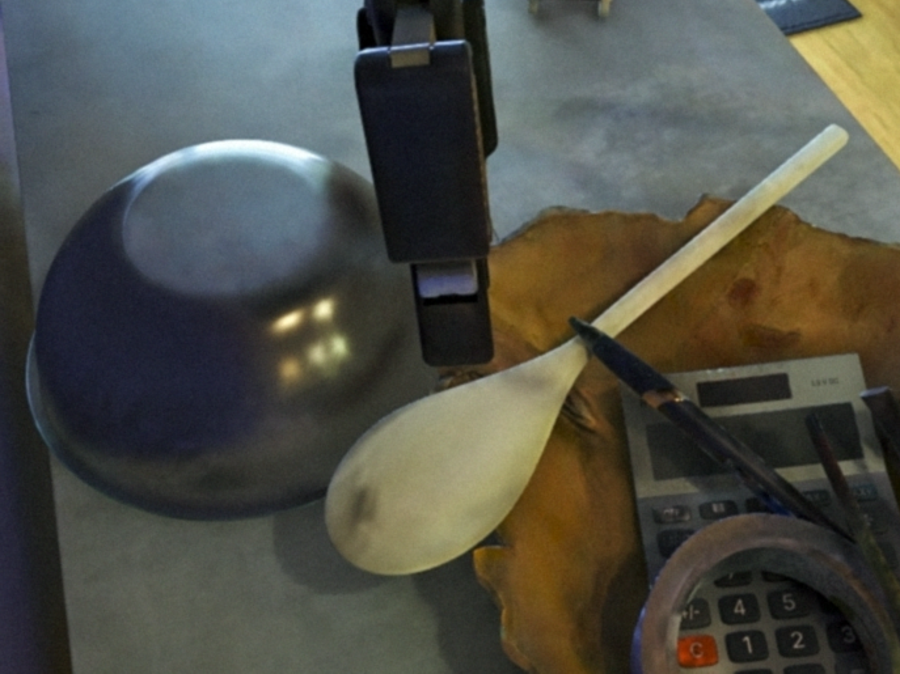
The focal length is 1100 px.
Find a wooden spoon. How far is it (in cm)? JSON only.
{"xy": [451, 449], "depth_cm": 41.3}
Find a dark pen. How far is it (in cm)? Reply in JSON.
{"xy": [625, 363], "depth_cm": 42.2}
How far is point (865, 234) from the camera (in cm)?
55.8
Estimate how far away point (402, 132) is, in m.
0.259
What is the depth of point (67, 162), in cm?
58.4
